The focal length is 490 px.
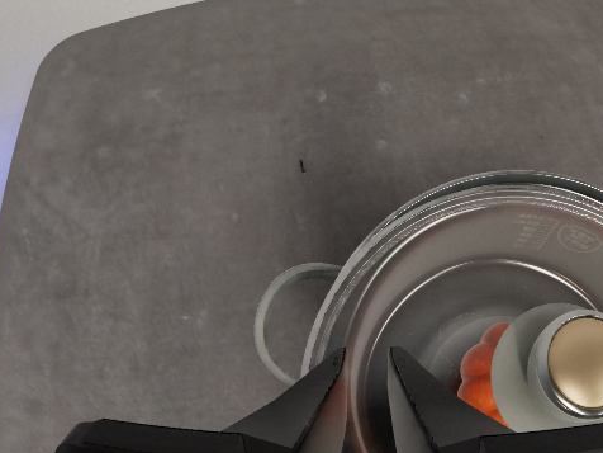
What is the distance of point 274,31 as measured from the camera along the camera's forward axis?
524mm

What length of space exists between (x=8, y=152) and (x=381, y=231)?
79.6cm

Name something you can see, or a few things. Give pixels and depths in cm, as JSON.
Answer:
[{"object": "steamer", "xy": [264, 306], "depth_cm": 25.9}]

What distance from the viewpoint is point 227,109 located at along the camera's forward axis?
0.481 meters

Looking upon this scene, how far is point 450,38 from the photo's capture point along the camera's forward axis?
1.607 ft

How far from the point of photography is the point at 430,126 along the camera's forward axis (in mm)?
442

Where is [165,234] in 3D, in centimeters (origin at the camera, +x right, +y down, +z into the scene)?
(-12.3, 0.7, 42.9)

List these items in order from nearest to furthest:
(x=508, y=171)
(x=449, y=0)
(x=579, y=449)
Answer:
(x=579, y=449) → (x=508, y=171) → (x=449, y=0)

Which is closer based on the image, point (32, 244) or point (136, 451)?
point (136, 451)

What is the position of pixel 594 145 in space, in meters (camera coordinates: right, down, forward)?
(0.285, -0.080, 0.411)

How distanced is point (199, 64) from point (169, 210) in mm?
181

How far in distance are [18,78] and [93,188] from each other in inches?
13.08

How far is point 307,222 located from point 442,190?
17.1 cm

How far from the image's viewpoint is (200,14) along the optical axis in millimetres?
556

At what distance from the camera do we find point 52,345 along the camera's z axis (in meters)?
0.397

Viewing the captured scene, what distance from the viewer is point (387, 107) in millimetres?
458

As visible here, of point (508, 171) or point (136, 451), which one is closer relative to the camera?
point (136, 451)

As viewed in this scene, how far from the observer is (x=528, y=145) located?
1.378 feet
